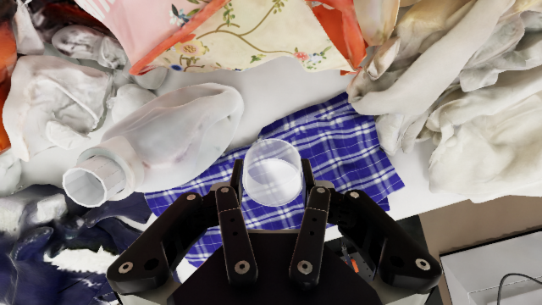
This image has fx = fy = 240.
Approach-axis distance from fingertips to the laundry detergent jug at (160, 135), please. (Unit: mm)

Estimated 67 mm.

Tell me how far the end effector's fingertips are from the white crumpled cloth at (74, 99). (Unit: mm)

Around 377 mm, I'd say.

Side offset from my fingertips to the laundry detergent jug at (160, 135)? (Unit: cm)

11.7 cm left, roughly.

